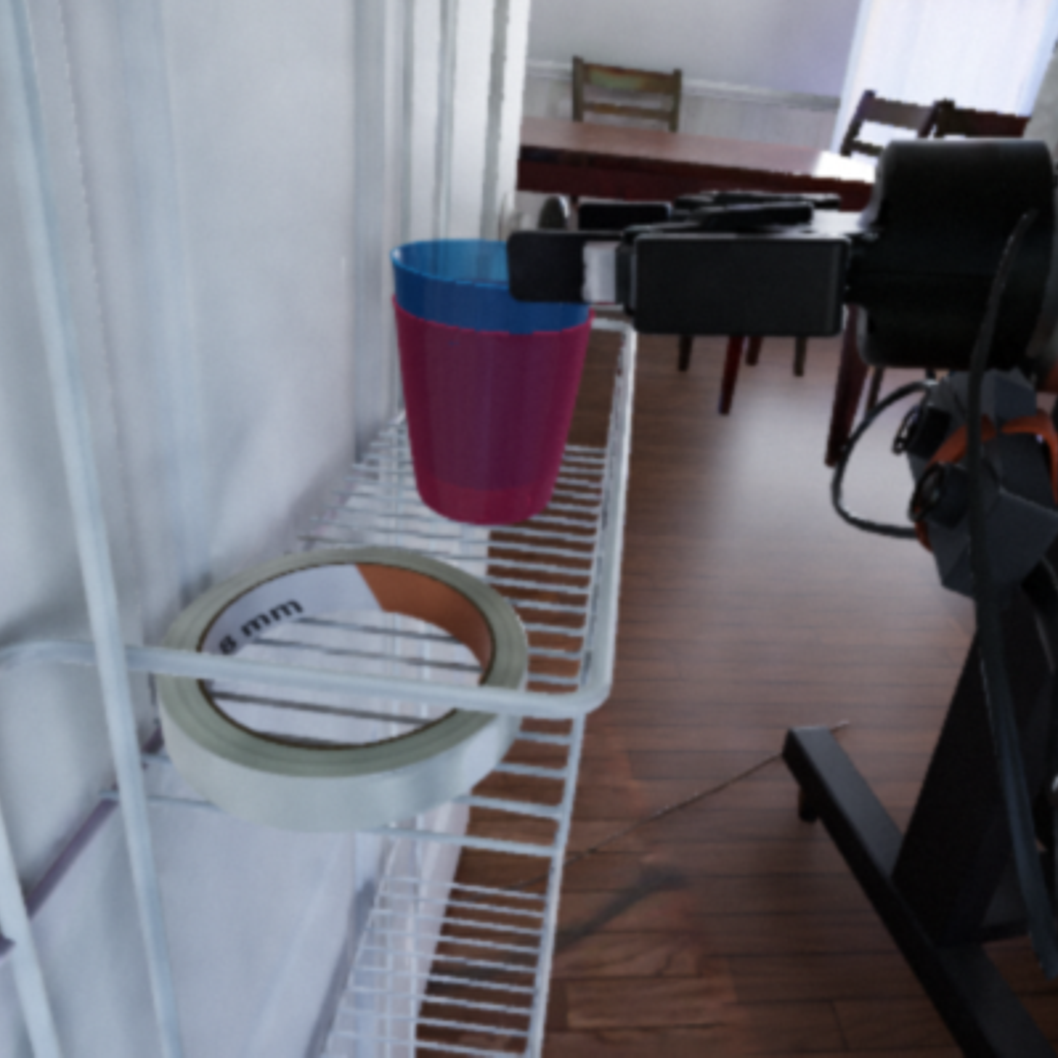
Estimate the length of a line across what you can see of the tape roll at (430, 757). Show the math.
True span: about 7.9 cm
Edge pixels: (164, 744), (479, 781)
Span in pixels = sqrt((479 - 164)^2 + (781 - 744)^2) = 317 px
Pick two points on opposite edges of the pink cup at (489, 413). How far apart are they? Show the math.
True span: about 6.2 cm
Edge pixels: (406, 408), (569, 419)
Span in pixels = sqrt((569 - 406)^2 + (419 - 408)^2) = 163 px
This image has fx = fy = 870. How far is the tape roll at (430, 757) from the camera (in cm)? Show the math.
Distance = focal length * true span / span in pixels = 870 * 7.9 / 317 = 21.7 cm
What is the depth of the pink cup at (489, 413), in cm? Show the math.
Distance = focal length * true span / span in pixels = 870 * 6.2 / 163 = 33.1 cm
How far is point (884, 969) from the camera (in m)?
1.051
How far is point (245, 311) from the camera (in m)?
0.275
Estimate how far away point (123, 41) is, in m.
0.202
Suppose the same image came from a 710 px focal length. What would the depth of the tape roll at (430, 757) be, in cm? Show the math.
Distance = focal length * true span / span in pixels = 710 * 7.9 / 317 = 17.7 cm
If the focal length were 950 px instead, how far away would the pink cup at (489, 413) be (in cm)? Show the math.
Distance = focal length * true span / span in pixels = 950 * 6.2 / 163 = 36.1 cm
